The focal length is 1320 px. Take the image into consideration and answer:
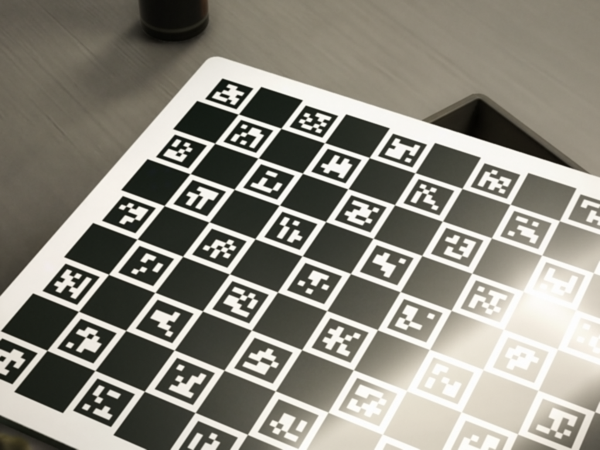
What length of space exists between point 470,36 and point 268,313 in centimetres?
33.8

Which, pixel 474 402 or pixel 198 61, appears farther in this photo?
pixel 198 61

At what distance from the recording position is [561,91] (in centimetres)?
72.6

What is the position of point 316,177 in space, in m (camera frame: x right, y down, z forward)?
(0.006, -0.019, 0.524)

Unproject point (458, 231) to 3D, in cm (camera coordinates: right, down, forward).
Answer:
(6.0, 0.2, 50.2)

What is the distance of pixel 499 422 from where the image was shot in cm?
44.1

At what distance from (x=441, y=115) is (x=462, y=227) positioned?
0.162 meters

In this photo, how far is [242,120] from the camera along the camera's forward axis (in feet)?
1.796

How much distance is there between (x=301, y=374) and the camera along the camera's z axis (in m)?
0.455

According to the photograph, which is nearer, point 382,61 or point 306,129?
point 306,129

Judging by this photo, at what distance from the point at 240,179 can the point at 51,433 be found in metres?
0.135

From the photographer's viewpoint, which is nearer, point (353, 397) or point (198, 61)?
point (353, 397)

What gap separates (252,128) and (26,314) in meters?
0.127

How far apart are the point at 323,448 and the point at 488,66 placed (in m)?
0.361

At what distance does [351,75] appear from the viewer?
0.736 m

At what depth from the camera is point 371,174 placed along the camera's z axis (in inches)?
20.64

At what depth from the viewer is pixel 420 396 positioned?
1.471ft

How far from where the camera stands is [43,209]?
660mm

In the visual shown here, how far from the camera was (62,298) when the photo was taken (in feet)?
1.577

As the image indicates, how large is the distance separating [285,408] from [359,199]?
0.104 m

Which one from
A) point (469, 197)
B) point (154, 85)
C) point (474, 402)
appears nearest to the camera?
point (474, 402)

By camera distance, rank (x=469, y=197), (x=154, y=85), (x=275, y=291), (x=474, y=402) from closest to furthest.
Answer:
(x=474, y=402)
(x=275, y=291)
(x=469, y=197)
(x=154, y=85)

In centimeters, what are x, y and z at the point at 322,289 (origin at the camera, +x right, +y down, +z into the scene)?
(0.8, 2.4, 48.2)
